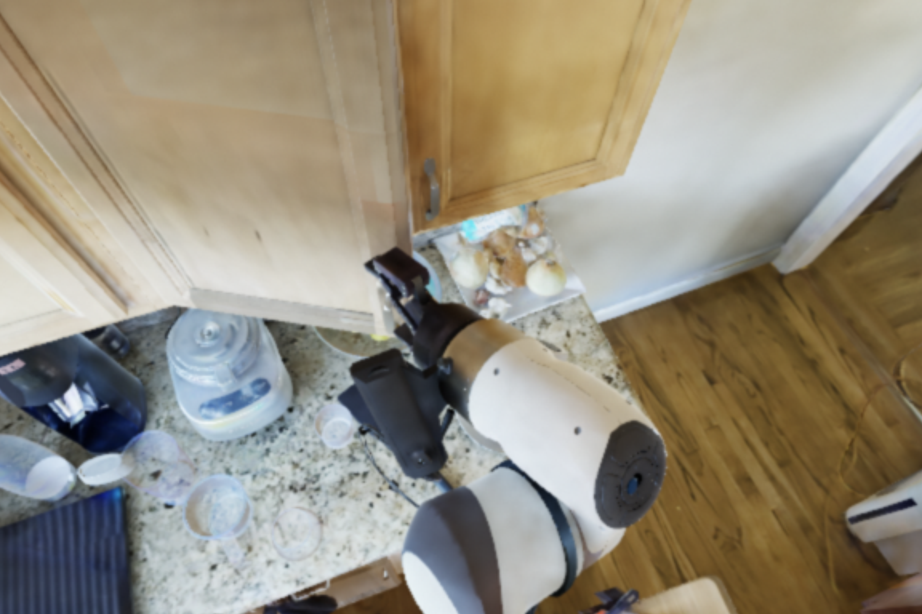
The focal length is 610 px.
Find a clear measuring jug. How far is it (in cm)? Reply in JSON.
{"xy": [215, 498], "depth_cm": 115.5}
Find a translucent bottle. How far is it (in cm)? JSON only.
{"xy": [45, 477], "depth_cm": 109.7}
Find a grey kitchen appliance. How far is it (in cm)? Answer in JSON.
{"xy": [226, 349], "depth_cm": 116.9}
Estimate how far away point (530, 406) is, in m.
0.42
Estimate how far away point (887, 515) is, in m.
1.81
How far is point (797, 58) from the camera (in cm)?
147.1
